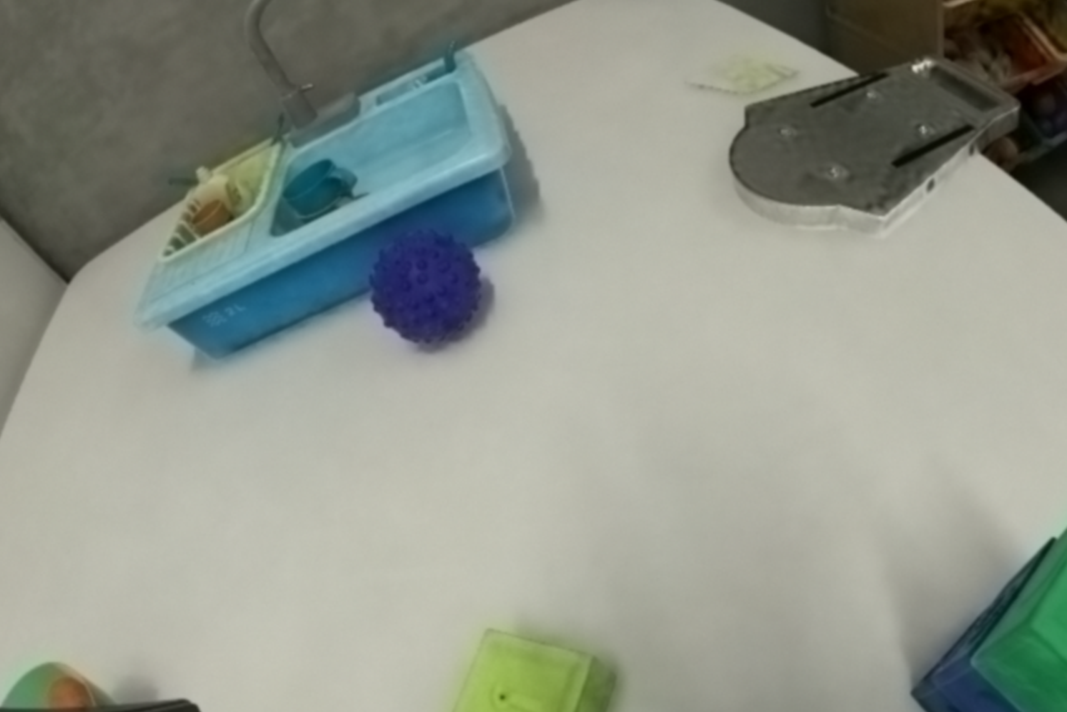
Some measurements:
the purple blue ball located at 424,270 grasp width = 80 mm
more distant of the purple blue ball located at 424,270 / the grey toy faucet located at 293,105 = the grey toy faucet
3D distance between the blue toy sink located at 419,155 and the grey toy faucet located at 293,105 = 148 mm
